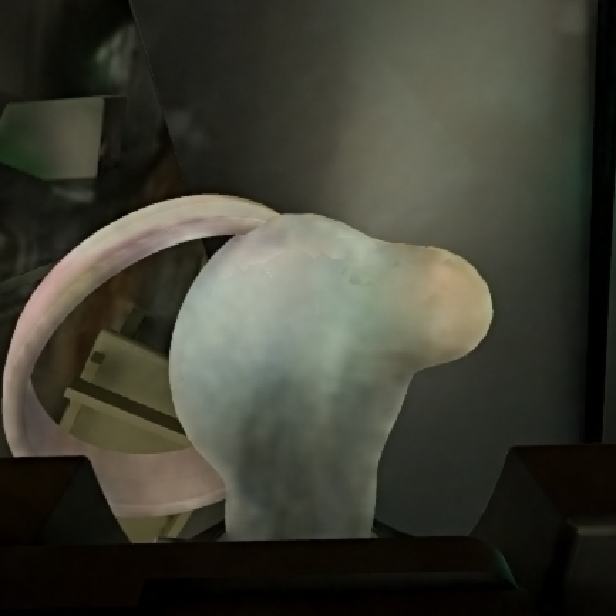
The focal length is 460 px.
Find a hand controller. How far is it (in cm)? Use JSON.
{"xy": [248, 394], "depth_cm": 8.4}
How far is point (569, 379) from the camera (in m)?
0.198
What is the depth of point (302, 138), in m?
0.161
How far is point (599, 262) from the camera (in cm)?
17.2
